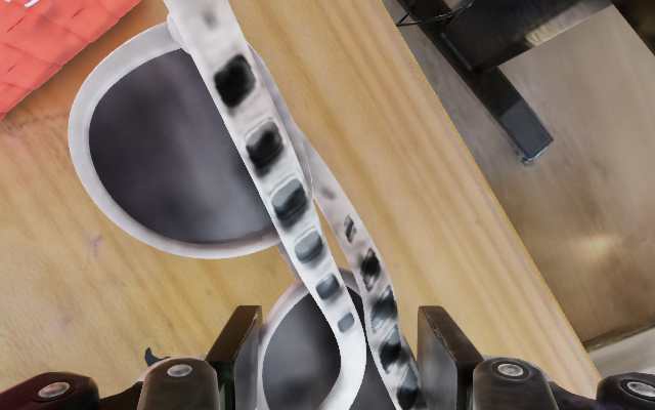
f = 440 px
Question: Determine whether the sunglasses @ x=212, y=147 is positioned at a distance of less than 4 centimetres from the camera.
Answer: No.

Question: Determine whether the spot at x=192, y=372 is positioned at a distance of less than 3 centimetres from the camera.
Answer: No.

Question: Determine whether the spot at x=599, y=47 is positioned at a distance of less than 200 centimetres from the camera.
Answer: Yes.

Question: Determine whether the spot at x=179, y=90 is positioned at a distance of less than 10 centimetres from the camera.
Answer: Yes.

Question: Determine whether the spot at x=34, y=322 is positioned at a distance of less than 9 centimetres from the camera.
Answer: No.

